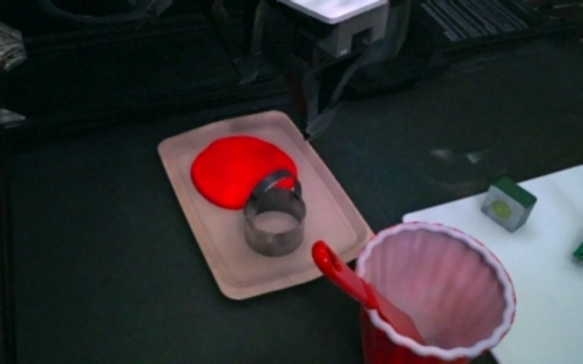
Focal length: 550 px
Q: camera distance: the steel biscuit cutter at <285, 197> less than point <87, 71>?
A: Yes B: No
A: A
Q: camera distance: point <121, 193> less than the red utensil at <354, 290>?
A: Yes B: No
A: B
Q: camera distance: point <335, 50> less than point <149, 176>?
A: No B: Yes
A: B
